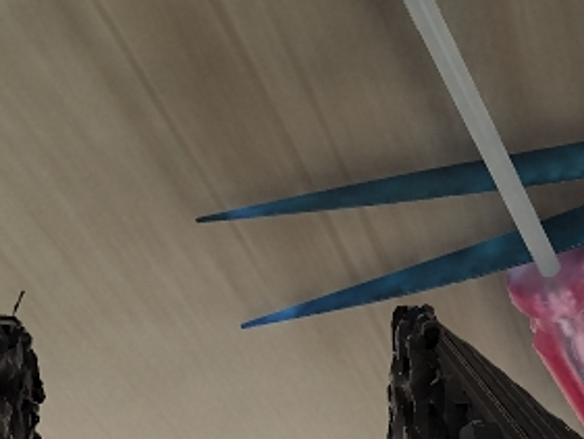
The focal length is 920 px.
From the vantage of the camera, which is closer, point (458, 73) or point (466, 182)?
point (458, 73)

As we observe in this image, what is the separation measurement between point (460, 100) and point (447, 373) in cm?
4.9

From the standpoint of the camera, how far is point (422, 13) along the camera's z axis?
0.107m

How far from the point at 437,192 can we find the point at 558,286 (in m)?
0.025

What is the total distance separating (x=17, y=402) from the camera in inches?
3.38

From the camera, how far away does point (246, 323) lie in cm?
15.3

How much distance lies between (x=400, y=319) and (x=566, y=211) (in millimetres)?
69

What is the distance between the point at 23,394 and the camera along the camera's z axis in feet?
0.289

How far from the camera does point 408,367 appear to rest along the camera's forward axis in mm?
85

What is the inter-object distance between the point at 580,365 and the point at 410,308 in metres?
0.075

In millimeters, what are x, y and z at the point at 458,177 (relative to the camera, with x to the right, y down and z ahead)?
(24, -6, 134)

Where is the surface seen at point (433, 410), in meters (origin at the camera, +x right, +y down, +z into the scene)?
(0.012, 0.016, 0.078)

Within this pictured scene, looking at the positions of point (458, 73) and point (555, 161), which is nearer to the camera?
point (458, 73)

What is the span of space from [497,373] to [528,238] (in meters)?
0.063

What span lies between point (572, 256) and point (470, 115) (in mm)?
37

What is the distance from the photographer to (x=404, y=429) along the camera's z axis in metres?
0.085

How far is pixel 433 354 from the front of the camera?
0.080m

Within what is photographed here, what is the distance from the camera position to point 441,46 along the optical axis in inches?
4.34

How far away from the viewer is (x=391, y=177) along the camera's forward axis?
0.447 feet

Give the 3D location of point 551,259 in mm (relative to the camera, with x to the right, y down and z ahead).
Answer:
(38, 6, 140)
